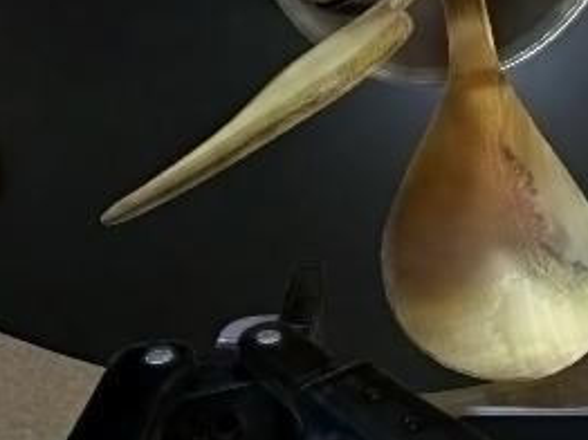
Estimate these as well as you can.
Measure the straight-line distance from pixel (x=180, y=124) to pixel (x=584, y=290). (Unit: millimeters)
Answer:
283mm
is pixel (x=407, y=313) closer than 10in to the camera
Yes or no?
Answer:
yes
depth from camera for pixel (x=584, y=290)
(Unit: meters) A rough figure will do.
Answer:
0.16m
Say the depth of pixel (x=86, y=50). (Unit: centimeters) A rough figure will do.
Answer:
36cm
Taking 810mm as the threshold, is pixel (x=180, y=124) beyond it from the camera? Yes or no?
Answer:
no
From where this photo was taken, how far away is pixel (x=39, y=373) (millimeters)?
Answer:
1365mm
